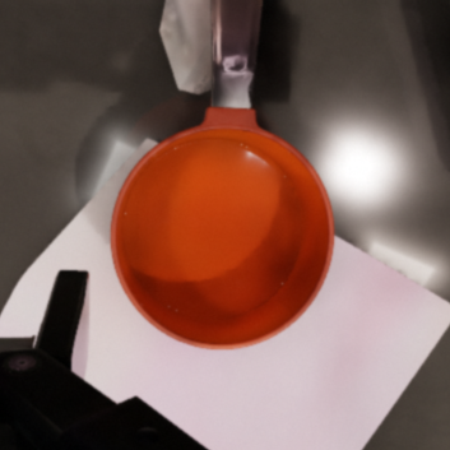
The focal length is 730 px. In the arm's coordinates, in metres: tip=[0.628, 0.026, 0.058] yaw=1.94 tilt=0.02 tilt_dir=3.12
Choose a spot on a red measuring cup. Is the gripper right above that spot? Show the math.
Red measuring cup: pixel (235, 217)
Going straight down, the gripper lands at: (230, 182)
Error right in the picture ≈ 0.003 m
Error up in the picture ≈ -0.012 m
Picture right, in the arm's axes = (cos(yaw), sin(yaw)) = (cos(1.94), sin(1.94)) = (-0.361, 0.933)
Picture up, in the arm's axes = (-sin(yaw), cos(yaw)) = (-0.933, -0.361)
Move = error right × picture right + error up × picture up = 0.003 × (-0.361, 0.933) + (-0.012) × (-0.933, -0.361) = (0.010, 0.007) m
New position = tip + move = (0.628, 0.026) + (0.010, 0.007) = (0.638, 0.033) m
Length of the move = √(0.010² + 0.007²) = 0.012 m
Lined up (within 0.02 m)? 0.012 < 0.02, so yes
